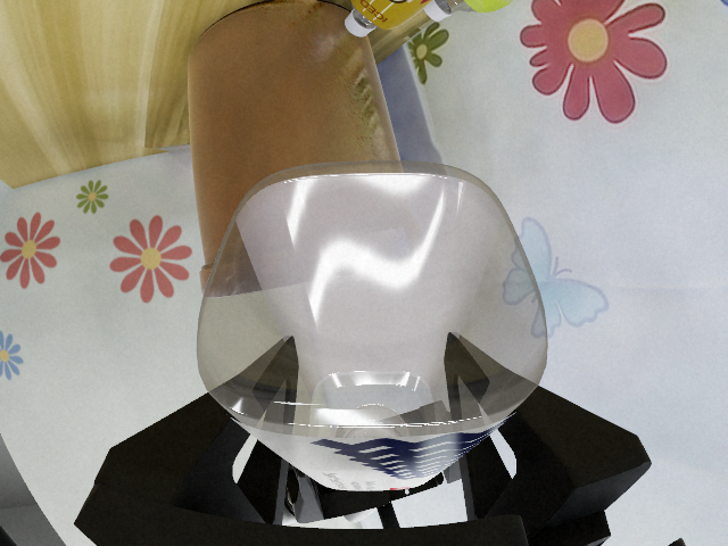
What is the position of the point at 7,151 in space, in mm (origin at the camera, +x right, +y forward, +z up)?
(-523, 278, 178)

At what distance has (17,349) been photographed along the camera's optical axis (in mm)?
363

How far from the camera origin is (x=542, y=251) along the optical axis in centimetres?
30.4

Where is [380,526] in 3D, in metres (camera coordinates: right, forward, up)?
(0.041, 0.686, -0.630)

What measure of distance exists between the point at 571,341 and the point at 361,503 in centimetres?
24.3

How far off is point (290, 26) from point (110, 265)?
49.0cm

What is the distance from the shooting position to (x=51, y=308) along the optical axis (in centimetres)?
41.2

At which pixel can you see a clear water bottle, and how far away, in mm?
(408, 284), 51 mm

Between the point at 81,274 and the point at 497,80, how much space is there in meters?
0.677

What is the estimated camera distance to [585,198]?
10.06 inches

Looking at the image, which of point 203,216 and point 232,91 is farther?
point 203,216

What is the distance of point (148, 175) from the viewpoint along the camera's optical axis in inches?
21.09

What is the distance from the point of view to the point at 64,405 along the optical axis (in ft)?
1.333

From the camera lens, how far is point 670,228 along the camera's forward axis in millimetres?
193

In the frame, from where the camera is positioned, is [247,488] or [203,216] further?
[203,216]

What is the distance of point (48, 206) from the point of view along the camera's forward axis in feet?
1.399

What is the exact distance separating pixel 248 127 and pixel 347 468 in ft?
0.865

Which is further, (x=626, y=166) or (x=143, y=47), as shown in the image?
(x=143, y=47)
